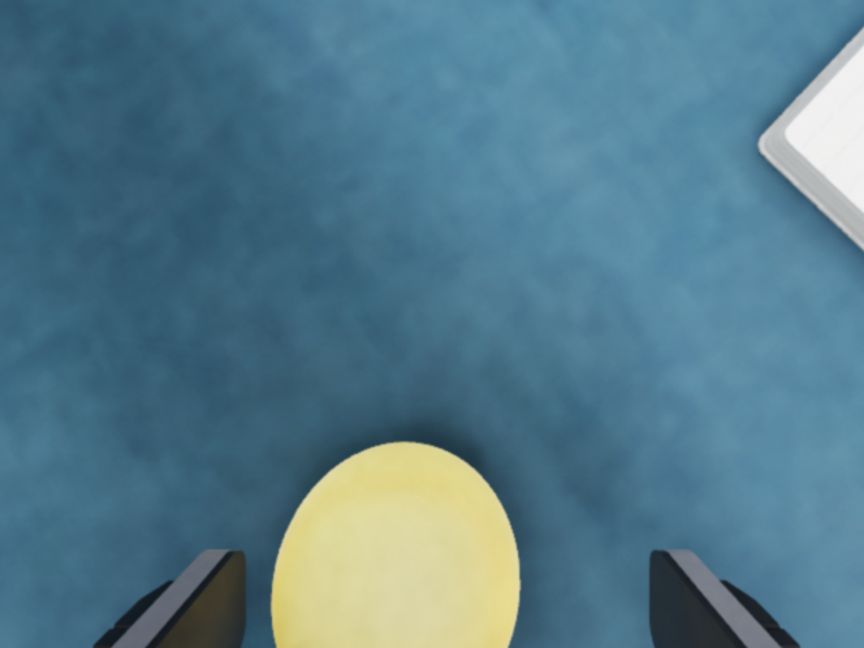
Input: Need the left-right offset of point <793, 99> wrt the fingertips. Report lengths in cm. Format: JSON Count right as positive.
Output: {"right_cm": 9.9}
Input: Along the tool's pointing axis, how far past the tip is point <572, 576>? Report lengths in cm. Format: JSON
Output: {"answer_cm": 2.0}
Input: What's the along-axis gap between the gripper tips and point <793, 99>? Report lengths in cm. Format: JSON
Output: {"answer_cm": 2.6}
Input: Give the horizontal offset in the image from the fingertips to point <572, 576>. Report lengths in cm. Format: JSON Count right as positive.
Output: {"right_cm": 3.4}
